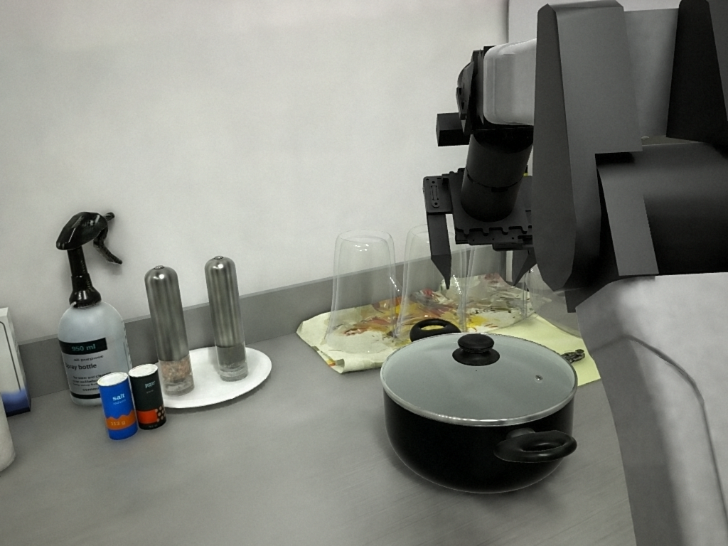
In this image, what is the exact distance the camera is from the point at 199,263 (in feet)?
3.530

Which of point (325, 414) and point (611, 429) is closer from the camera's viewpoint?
point (611, 429)

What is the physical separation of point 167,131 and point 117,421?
0.491 m

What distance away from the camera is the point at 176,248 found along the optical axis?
1.049m

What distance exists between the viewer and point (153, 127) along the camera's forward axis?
38.75 inches

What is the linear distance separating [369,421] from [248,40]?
0.696 meters

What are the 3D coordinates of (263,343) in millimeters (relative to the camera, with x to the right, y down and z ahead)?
(-200, 141, 1141)

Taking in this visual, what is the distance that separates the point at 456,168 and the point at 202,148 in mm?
575

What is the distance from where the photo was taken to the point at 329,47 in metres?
1.104

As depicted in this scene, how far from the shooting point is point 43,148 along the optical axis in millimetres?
914

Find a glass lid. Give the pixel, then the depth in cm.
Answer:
(444, 362), 72.0 cm

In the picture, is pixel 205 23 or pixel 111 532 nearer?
pixel 111 532

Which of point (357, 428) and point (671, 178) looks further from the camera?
point (357, 428)

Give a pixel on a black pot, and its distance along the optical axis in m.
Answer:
(485,458), 0.635 m

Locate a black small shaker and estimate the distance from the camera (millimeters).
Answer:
[152, 392], 840 millimeters

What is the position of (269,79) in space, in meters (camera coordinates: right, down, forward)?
(-0.176, -0.359, 1.061)

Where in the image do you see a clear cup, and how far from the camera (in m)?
(369, 298), 1.028 m

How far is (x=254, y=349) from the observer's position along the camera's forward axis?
3.523ft

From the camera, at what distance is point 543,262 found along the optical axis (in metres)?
0.270

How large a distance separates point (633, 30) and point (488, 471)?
1.653ft

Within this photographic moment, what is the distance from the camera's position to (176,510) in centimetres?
67.8
